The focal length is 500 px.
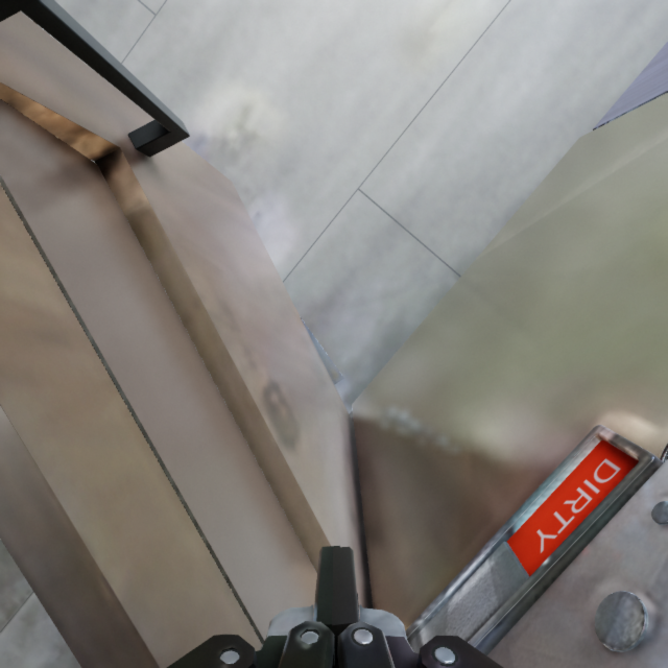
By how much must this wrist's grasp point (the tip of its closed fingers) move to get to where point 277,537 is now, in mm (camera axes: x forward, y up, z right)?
(129, -41, -34)

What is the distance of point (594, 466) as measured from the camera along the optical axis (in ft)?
0.855

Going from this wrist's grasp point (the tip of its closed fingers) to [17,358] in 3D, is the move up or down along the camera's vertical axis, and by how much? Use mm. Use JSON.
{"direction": "up", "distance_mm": 72}

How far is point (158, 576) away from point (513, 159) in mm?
930

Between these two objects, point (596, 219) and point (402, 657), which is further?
point (596, 219)

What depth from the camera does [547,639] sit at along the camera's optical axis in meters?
0.210

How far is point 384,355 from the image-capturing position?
95.7 centimetres

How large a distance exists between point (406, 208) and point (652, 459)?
0.749 m

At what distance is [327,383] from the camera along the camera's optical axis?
770mm

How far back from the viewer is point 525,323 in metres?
0.480

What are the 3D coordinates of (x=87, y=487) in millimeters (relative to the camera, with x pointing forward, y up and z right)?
(138, -43, -68)

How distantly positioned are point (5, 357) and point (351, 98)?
87.9 centimetres

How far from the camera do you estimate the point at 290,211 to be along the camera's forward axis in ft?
3.014

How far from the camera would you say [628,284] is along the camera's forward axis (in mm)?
368

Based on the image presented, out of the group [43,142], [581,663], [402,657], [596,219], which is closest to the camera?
[402,657]

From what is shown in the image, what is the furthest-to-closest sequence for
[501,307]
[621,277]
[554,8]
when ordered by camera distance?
[554,8]
[501,307]
[621,277]

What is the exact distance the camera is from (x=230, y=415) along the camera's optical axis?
0.329m

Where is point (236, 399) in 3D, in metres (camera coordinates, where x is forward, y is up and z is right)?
(0.337, -0.044, -0.066)

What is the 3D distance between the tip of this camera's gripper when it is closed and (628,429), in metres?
0.190

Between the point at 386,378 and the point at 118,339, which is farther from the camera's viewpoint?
the point at 386,378

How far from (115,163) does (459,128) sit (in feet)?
2.413

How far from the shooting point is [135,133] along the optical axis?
1.125 feet

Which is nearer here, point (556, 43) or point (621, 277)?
point (621, 277)

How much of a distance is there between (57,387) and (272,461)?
21.5cm

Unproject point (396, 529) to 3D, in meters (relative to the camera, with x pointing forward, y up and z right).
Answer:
(0.413, -0.163, 0.052)

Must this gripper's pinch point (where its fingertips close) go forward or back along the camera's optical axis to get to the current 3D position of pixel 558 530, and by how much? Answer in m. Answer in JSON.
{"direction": "forward", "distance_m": 0.086}

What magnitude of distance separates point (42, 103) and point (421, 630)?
337mm
